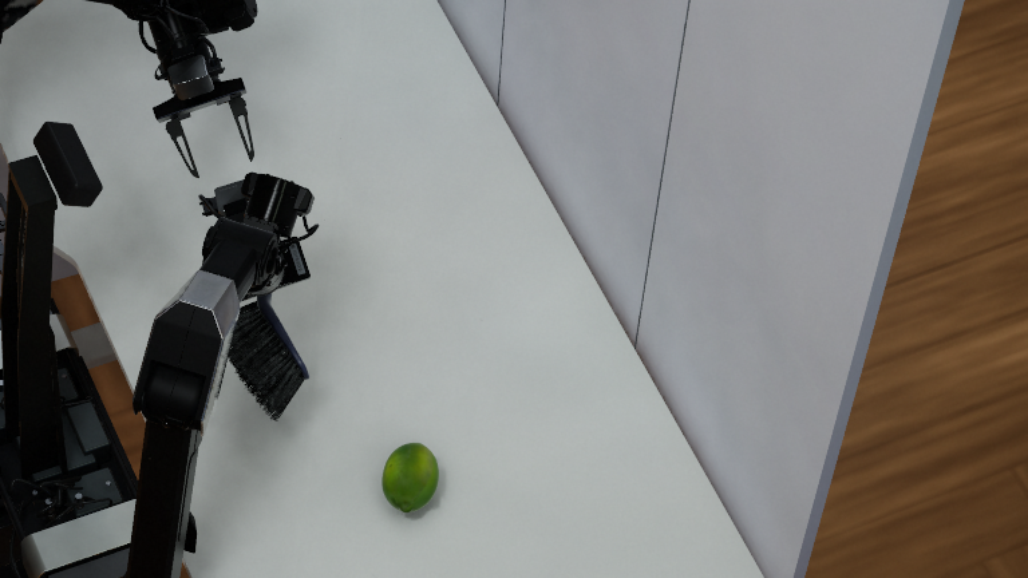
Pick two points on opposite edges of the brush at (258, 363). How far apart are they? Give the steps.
True size ≈ 7.1 cm
Edges: (237, 373), (294, 346)
Size in the image = sqrt((294 - 237)^2 + (373 - 346)^2) = 63 px
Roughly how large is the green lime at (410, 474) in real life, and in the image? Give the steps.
True size ≈ 8.0 cm
Edges: (410, 443), (410, 512)
Size in the image = 512 - 443 = 69 px
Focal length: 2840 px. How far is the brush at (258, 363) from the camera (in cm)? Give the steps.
Depth = focal length * true size / size in the image = 2840 * 7.1 / 63 = 320.1 cm
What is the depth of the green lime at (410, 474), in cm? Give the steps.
Depth = focal length * true size / size in the image = 2840 * 8.0 / 69 = 329.3 cm
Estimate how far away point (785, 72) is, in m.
2.725
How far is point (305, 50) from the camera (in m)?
3.630
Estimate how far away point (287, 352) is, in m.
3.204
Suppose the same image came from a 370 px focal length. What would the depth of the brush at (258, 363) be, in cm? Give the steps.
Depth = focal length * true size / size in the image = 370 * 7.1 / 63 = 41.7 cm
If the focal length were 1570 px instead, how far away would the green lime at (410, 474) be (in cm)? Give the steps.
Depth = focal length * true size / size in the image = 1570 * 8.0 / 69 = 182.0 cm
